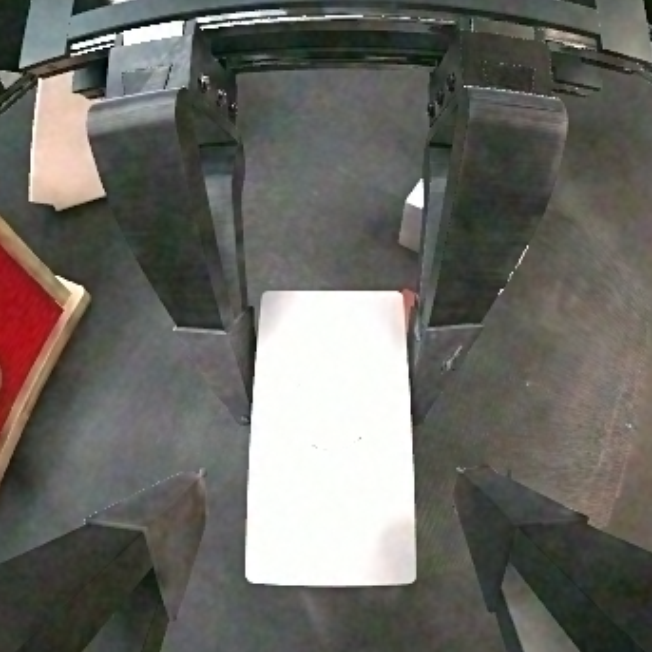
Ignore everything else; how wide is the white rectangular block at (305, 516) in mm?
35
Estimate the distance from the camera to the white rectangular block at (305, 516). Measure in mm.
84
